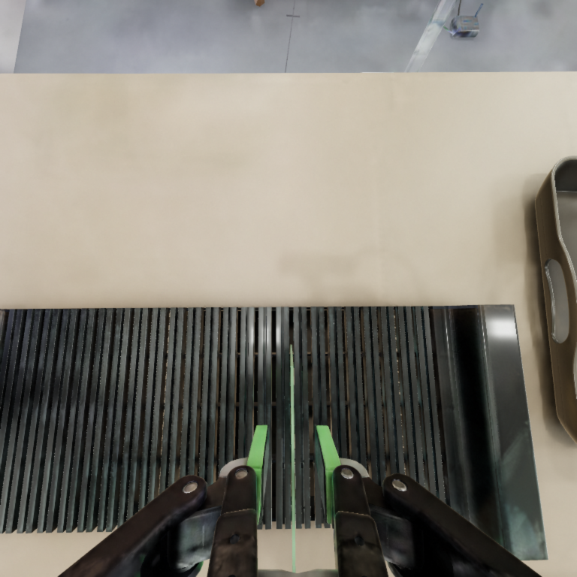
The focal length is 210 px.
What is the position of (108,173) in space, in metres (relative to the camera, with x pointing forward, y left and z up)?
(0.232, 0.198, 0.127)

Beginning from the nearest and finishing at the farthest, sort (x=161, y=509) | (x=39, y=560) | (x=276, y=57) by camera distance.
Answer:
(x=161, y=509) → (x=39, y=560) → (x=276, y=57)

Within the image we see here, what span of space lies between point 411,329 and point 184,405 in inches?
8.18

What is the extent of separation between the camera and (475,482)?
16.6 centimetres

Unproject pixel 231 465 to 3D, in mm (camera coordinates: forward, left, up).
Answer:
(99, 27, -83)

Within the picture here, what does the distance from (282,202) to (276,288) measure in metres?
0.094

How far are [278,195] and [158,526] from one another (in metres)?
0.243

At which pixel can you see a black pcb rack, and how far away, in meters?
(95, 462), 0.173 meters

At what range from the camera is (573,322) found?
0.180m

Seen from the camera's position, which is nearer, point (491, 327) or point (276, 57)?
point (491, 327)

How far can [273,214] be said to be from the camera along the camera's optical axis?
228 mm

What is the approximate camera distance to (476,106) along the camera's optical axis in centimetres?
24.7

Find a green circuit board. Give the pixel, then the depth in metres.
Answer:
[292, 481], 0.108 metres

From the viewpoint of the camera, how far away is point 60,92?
243 millimetres

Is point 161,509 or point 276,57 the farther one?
point 276,57

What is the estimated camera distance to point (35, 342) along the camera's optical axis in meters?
0.184

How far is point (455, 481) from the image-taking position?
0.570ft

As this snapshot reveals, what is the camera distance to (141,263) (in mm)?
221

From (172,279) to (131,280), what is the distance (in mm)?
42
